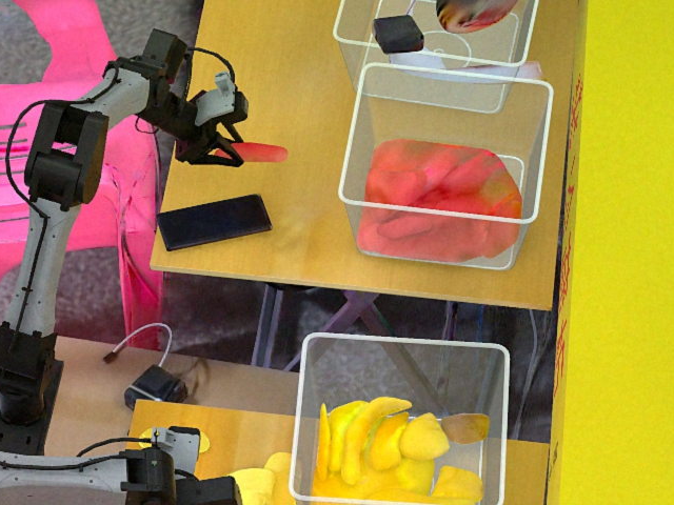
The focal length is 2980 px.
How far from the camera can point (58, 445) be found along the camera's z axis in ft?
15.321

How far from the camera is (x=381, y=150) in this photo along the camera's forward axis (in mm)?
4581

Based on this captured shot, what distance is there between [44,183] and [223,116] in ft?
1.208

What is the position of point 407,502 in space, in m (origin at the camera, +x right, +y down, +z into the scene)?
(0.098, 0.349, 4.159)

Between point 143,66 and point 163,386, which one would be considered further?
point 163,386

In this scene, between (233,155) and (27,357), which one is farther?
(233,155)

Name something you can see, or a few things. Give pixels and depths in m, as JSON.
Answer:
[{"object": "clear bin", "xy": [526, 113], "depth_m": 4.548}, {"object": "black phone", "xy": [236, 213], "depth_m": 4.496}]

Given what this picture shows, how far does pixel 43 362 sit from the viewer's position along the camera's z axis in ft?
13.712

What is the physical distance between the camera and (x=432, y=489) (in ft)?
13.837

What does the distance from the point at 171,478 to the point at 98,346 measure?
3.762 feet

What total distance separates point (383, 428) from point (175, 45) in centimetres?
65.3

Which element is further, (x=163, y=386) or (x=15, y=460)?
(x=163, y=386)

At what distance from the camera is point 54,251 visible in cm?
414.5

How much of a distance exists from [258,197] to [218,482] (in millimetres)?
882

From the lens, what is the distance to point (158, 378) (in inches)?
185.82

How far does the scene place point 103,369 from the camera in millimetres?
4773

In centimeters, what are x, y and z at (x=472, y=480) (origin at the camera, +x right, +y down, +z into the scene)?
(19.1, 32.3, 421.5)

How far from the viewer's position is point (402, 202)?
14.710 ft
